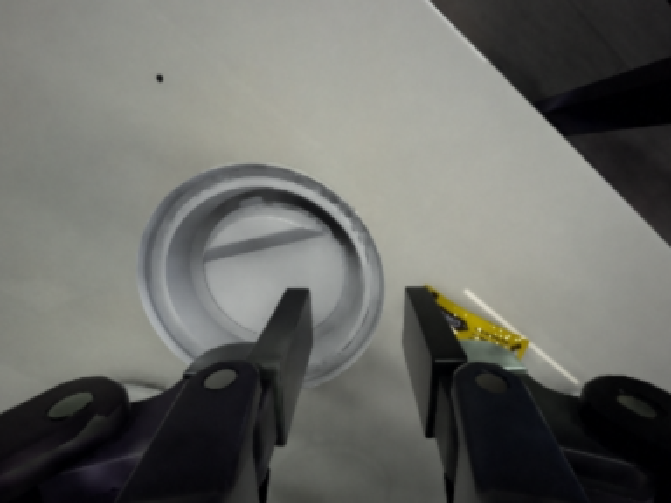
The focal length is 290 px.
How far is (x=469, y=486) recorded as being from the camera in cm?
3.4

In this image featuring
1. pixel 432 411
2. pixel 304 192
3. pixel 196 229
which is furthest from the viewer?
pixel 196 229

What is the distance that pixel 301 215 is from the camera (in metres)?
0.114

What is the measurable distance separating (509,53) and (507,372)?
3.913 ft

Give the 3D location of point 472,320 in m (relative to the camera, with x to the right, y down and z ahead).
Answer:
(0.113, 0.057, 0.229)

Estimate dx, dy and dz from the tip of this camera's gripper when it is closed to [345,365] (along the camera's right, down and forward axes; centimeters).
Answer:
(-0.3, 2.5, 2.3)

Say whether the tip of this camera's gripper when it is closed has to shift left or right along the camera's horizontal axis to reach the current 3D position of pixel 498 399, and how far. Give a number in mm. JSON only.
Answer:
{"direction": "right", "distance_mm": 17}

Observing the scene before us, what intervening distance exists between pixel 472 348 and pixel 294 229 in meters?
0.074

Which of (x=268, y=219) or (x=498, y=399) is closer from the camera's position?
(x=498, y=399)

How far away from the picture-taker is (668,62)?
403mm

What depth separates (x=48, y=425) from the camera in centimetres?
4.1

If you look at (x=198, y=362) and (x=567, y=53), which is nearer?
(x=198, y=362)

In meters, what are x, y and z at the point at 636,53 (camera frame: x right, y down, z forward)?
(0.971, -0.638, 0.853)

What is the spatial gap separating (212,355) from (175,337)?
0.236 feet

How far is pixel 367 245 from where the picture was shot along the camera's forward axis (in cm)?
10.7

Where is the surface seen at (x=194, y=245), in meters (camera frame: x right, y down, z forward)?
(-0.058, -0.002, 0.125)

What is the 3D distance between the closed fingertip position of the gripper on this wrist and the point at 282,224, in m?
0.045

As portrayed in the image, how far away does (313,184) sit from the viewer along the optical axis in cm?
10.2

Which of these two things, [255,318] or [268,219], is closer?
[268,219]

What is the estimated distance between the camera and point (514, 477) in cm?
3.1

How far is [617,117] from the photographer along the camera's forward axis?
0.507 m

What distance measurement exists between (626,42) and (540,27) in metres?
0.284

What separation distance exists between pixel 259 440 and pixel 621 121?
0.775 m

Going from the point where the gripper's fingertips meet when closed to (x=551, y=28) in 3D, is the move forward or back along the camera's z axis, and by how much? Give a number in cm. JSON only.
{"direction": "forward", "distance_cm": 76.4}

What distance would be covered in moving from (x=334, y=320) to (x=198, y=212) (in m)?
0.071

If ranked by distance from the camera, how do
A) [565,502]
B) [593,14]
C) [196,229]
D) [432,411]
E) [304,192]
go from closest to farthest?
[565,502] → [432,411] → [304,192] → [196,229] → [593,14]

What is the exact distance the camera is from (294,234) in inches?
4.52
